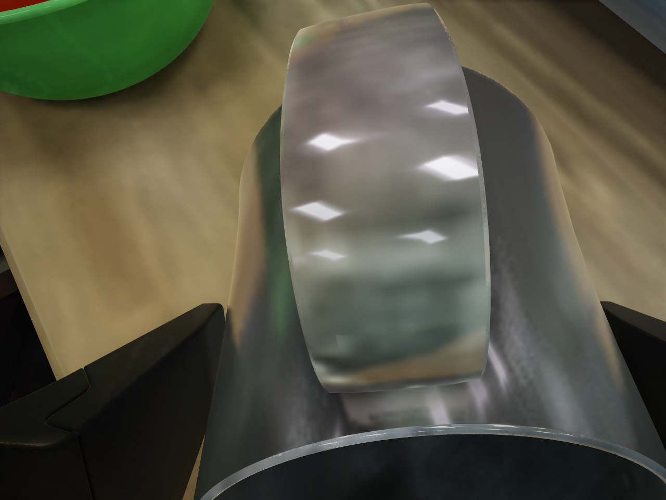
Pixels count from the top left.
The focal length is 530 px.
Question: What's the depth of the surface at (606,464) in this frame? Give it in cm. Just the number.
Answer: 9.0

Question: Tell me the distance from the camera to the surface at (304,242). Give it in cm. Just the number.
Answer: 4.1

Question: Can you tell if the surface at (527,411) is closer to the camera than the surface at (72,53)?
Answer: yep

Question: Where along the depth axis is the surface at (122,476), counting from the camera? Give it in cm. Just the number.
Answer: 6.9

Question: Please tell me the depth of the surface at (226,340) as seen from the camera. Give it in cm. Just the number.
Answer: 8.5

Question: Let me know the depth of the surface at (249,366). Give it in cm. Just the number.
Answer: 7.0

